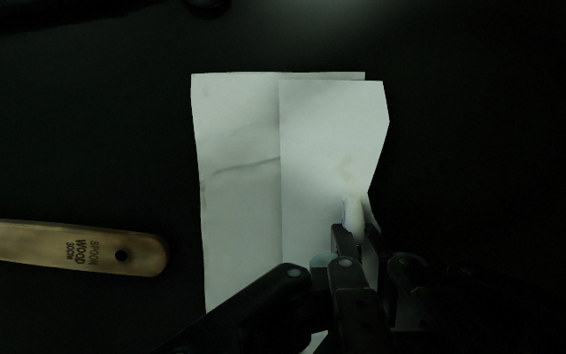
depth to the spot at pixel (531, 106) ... 17 cm
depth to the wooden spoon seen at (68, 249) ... 17 cm
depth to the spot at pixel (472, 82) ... 16 cm
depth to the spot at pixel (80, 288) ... 19 cm
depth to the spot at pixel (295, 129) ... 16 cm
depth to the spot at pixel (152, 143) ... 17 cm
